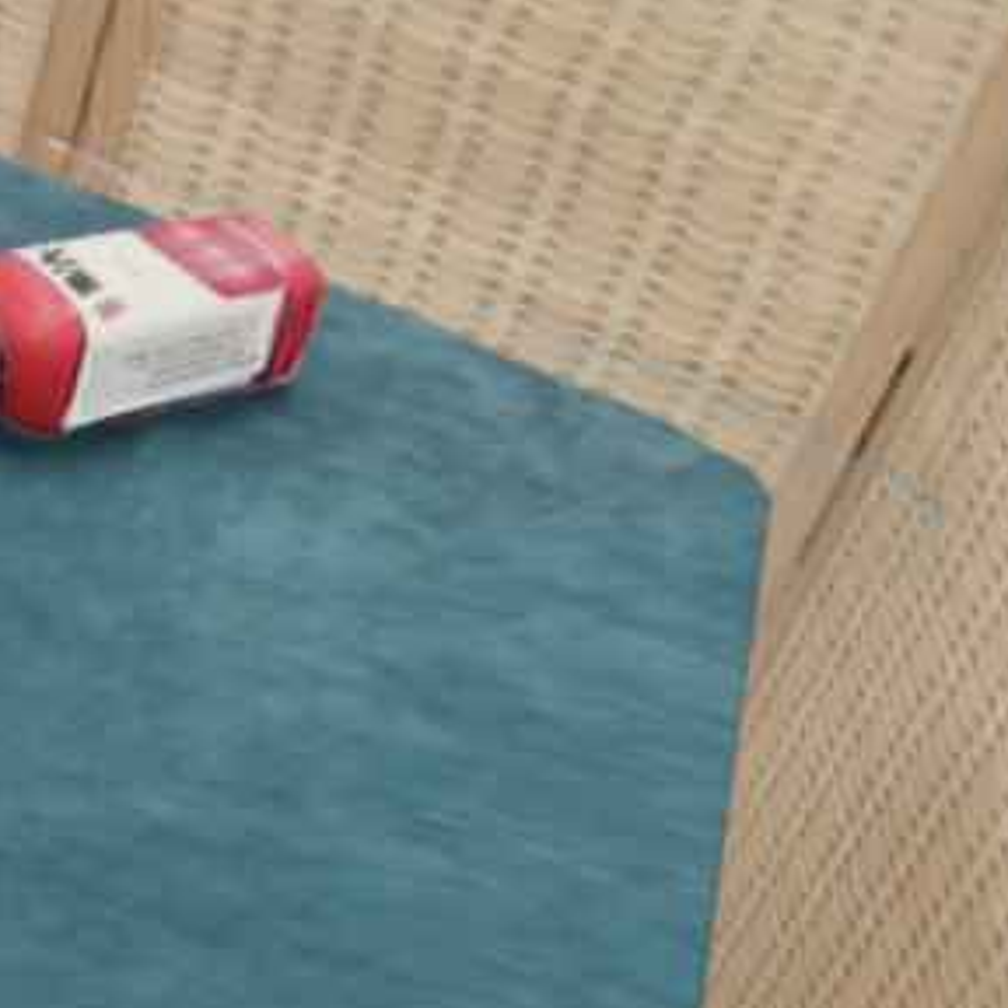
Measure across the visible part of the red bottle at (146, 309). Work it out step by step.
True span ≈ 7.4 cm
Opposite edges: (130, 231), (167, 409)
Span in pixels = sqrt((167 - 130)^2 + (409 - 231)^2) = 182 px
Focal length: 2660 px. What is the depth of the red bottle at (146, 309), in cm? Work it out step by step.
Distance from the camera = focal length * true span / span in pixels = 2660 * 7.4 / 182 = 108.2 cm
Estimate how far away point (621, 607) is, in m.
1.101
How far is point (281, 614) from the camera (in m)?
1.027
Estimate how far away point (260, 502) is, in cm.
108.3
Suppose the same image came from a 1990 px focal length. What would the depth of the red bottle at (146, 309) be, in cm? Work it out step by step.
Distance from the camera = focal length * true span / span in pixels = 1990 * 7.4 / 182 = 80.9 cm
